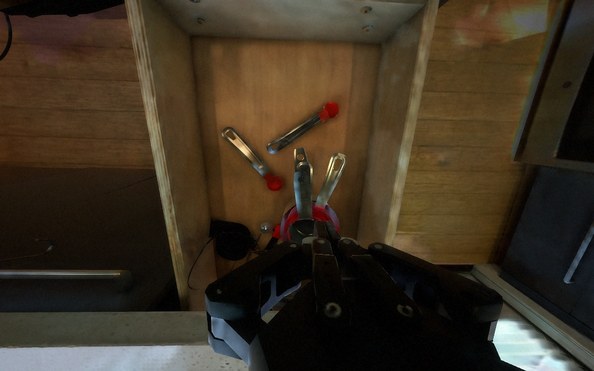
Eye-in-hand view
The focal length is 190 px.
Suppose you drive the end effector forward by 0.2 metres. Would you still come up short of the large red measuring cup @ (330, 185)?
no
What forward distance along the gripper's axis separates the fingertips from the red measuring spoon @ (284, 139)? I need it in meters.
0.119 metres
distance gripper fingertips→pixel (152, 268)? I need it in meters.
0.286 metres
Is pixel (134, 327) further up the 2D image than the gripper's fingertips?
no
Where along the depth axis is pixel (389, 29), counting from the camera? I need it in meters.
0.210 metres
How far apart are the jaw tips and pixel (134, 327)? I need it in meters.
0.215 metres
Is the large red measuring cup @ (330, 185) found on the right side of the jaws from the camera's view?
yes
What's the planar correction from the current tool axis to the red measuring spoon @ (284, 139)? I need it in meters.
0.037 metres to the left, 0.083 metres up
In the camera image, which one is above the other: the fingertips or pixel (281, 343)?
the fingertips
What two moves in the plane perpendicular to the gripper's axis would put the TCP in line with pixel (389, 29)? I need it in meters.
0.082 metres to the right, 0.199 metres up
